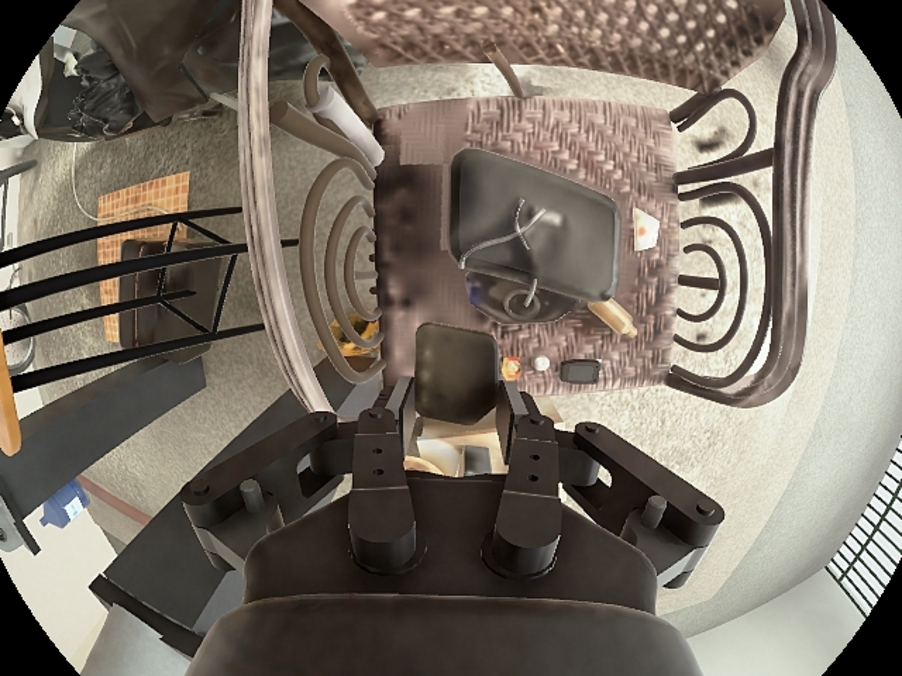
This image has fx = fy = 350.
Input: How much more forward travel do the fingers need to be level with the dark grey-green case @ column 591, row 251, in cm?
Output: Approximately 27.9 cm.
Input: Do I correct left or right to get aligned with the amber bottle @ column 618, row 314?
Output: Right.
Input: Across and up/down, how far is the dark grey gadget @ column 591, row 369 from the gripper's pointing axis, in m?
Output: Shift 0.206 m right and 0.105 m down.
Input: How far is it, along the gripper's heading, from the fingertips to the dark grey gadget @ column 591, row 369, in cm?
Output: Looks like 34.4 cm.
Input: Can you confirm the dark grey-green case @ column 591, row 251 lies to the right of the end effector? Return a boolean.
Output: True
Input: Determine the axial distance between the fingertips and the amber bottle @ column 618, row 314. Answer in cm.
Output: 32.5 cm from the fingertips.
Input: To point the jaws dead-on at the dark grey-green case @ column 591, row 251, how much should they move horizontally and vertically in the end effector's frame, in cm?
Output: Move 16.6 cm right and 7.4 cm up.
